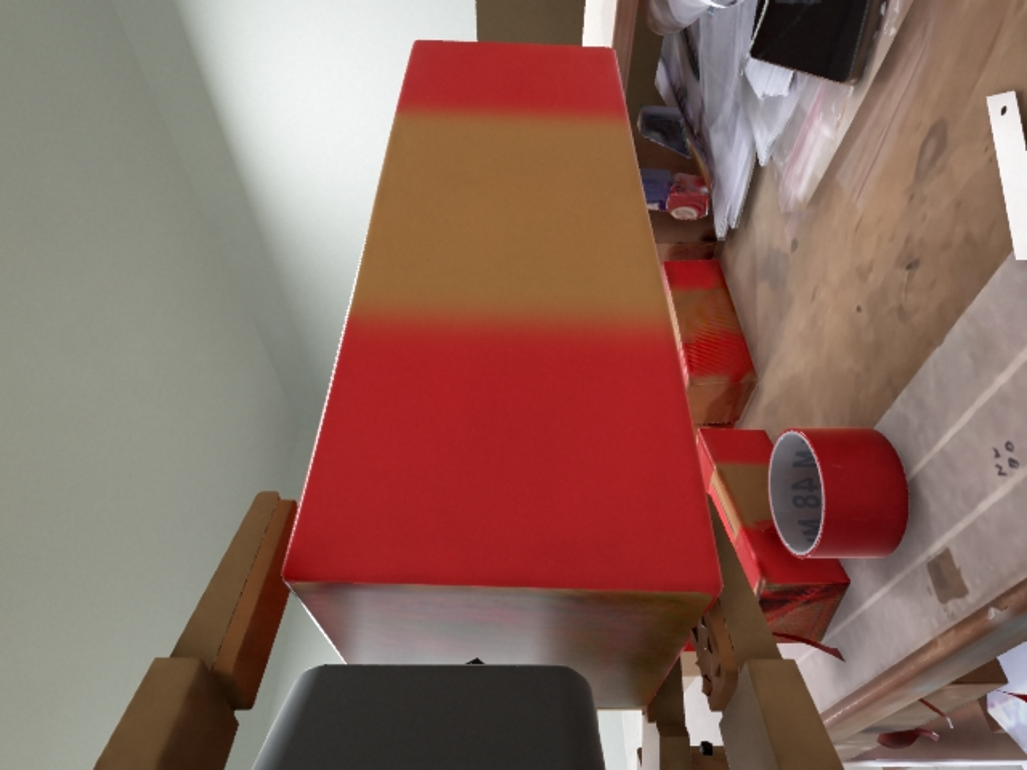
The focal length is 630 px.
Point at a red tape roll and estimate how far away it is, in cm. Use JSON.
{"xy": [862, 507], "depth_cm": 39.9}
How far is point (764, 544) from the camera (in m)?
0.499
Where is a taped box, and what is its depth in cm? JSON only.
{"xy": [451, 374], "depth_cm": 12.0}
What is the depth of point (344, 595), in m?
0.100
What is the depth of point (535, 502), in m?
0.103
